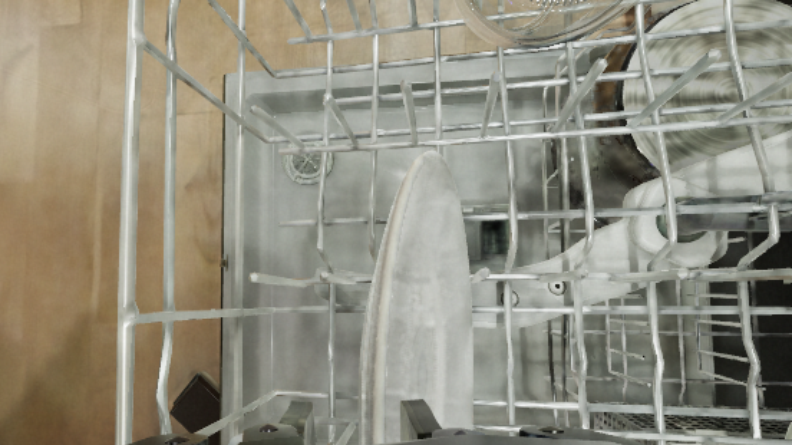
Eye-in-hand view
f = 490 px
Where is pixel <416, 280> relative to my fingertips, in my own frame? Right 30 millimetres, up 49 millimetres, forward 62 millimetres.
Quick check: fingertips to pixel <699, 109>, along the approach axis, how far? 114 millimetres.
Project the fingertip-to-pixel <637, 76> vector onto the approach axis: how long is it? 130 millimetres.
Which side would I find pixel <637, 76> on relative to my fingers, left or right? Right.
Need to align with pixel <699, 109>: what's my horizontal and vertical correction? Right 200 millimetres, up 147 millimetres.
